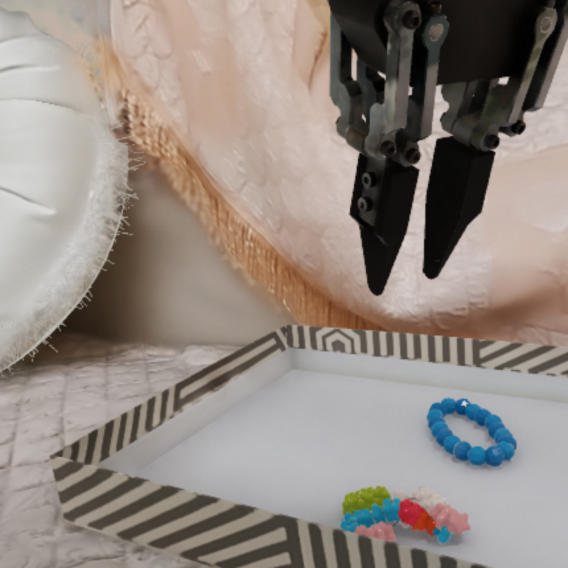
the blue beaded bracelet at (506, 437) depth: 41.6 cm
the multicolour twisted bracelet at (407, 506) distance from lens: 35.1 cm
est. distance the blue beaded bracelet at (506, 437) to the spot at (250, 459): 14.6 cm
